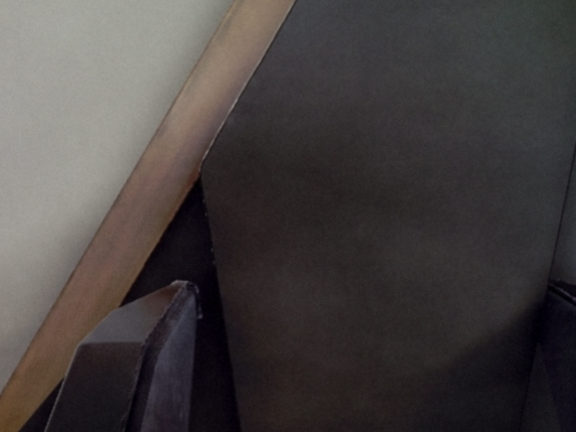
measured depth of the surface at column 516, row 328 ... 9.9 centimetres
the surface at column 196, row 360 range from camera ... 12.4 centimetres
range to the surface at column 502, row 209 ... 9.3 centimetres
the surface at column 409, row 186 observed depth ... 9.2 centimetres
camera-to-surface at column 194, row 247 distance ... 12.2 centimetres
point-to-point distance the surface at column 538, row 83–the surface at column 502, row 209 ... 1.5 centimetres
